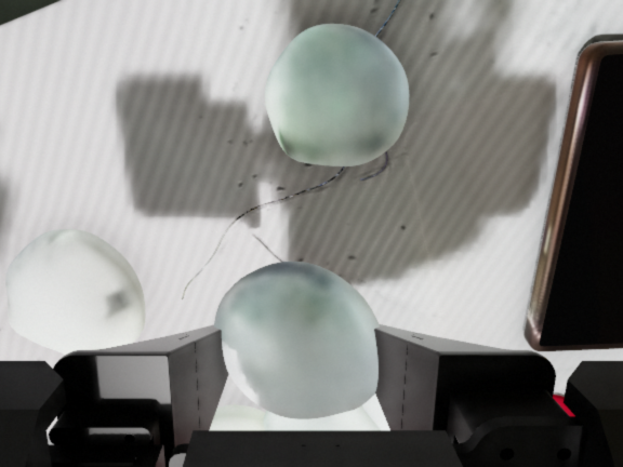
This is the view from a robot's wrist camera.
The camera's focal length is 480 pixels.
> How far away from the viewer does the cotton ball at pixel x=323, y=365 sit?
Around 6.2 in.
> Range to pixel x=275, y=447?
Around 3.4 in.
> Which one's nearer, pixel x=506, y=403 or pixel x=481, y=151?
Pixel x=506, y=403.
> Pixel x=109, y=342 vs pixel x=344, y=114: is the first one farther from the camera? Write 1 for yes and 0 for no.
1
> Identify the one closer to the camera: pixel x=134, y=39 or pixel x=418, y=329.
Pixel x=134, y=39.
